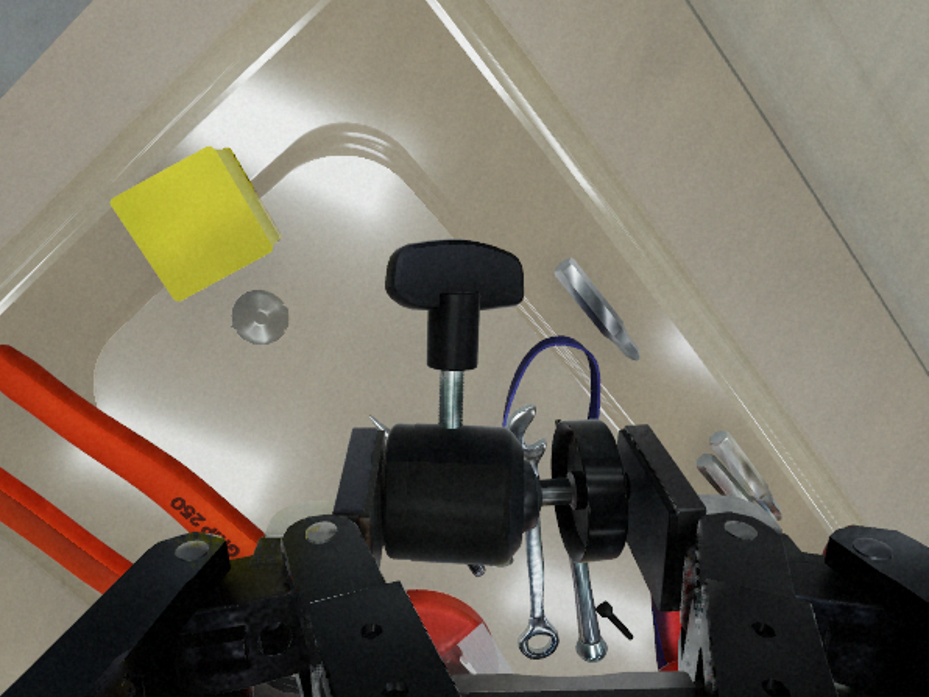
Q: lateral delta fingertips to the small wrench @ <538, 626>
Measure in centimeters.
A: right by 2.2 centimeters
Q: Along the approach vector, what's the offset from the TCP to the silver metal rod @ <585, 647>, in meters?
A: approx. 0.046 meters
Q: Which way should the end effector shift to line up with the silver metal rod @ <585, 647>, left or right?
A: right
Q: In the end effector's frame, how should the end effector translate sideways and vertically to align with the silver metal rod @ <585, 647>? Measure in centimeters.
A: right by 3.8 centimeters, then down by 9.7 centimeters
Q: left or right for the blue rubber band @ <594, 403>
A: right
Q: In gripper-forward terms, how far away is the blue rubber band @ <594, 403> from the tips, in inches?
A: approx. 2.1 inches
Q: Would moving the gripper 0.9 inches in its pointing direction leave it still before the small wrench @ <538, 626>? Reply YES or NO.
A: YES
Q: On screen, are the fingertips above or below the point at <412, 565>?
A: above
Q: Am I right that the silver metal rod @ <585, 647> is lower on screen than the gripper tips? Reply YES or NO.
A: YES
